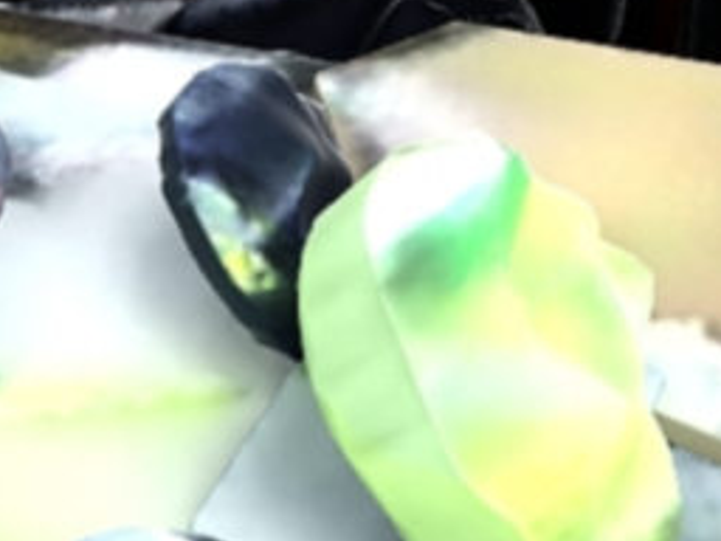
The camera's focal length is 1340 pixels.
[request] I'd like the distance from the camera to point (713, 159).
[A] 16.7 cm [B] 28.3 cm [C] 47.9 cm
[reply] C
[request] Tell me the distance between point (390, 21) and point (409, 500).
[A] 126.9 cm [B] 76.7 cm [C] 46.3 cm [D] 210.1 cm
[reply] B
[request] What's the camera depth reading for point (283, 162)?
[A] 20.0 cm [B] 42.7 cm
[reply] B
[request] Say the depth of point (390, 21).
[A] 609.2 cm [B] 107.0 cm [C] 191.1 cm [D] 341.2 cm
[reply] B
